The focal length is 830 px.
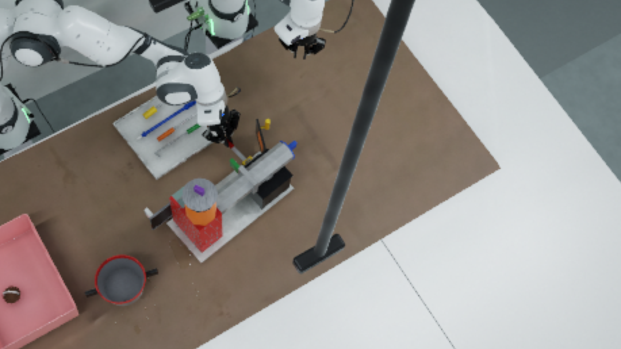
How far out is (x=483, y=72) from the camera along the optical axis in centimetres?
279.1

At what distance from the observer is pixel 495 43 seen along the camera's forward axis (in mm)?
2841

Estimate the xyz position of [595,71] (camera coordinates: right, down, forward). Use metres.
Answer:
(1.271, -0.461, 3.711)

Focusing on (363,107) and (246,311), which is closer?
(363,107)

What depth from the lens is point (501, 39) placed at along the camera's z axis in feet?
9.352

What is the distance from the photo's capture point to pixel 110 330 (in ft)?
7.668

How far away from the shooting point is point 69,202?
2472 millimetres

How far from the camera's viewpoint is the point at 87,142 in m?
2.550

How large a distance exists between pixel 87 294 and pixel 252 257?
18.91 inches

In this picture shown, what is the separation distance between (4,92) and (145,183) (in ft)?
1.596

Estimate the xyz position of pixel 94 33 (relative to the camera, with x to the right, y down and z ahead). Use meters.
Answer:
(-0.550, -0.359, 2.106)

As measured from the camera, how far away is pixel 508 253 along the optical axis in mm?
2544

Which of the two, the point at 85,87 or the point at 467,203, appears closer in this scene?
the point at 467,203

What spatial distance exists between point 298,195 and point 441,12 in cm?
85.3

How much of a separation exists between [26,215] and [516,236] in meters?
1.456

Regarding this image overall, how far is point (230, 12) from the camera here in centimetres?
273.0

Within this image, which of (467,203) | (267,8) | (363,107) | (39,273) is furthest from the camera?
(267,8)

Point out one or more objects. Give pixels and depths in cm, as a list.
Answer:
- lid (199, 200): 214.0 cm
- pink box (12, 252): 239.3 cm
- toy furnace (268, 168): 236.4 cm
- bucket (121, 277): 239.2 cm
- tray (169, 161): 254.6 cm
